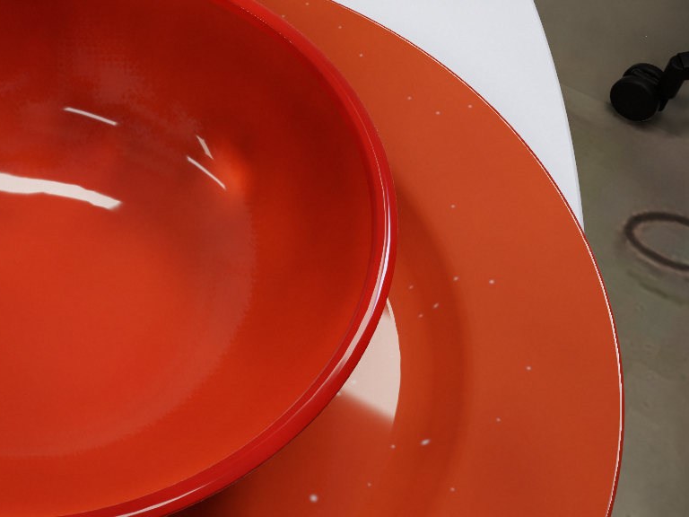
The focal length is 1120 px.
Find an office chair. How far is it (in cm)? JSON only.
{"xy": [642, 80], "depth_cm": 132.2}
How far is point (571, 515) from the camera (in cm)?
24.7
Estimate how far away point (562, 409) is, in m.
0.264
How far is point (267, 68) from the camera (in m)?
0.285
